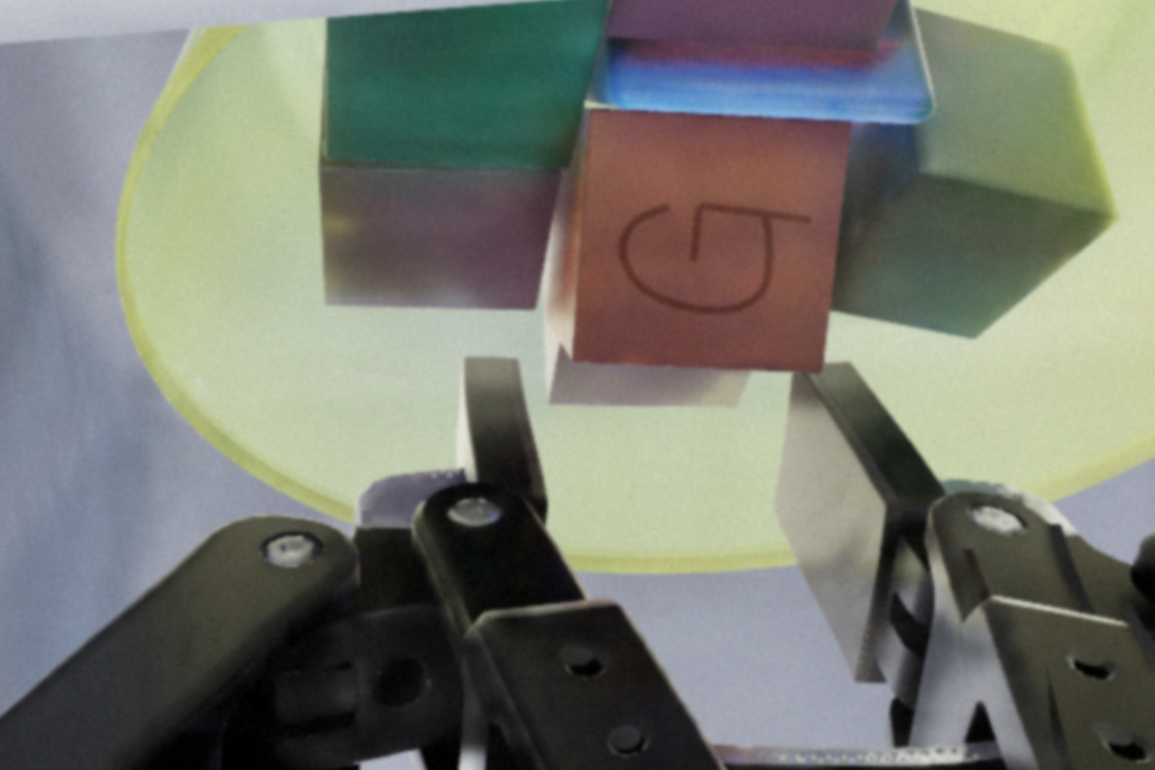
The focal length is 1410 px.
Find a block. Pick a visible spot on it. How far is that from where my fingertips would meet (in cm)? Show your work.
Where the fingertips would meet: at (645, 432), depth: about 17.5 cm
Block: at (370, 213), depth: about 15.1 cm
Ahead = object depth - fingertip depth = 15.1 - 17.5 = -2.4 cm
Right of the fingertips: about -3.3 cm
Down from the fingertips: about -2.4 cm
Straight-line distance = sqrt(ahead^2 + right^2 + down^2) = sqrt((-2.4)^2 + (-3.3)^2 + (-2.4)^2) = 4.7 cm
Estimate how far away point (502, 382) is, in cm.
16.2
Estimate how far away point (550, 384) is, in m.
0.183
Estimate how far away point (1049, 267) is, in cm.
15.9
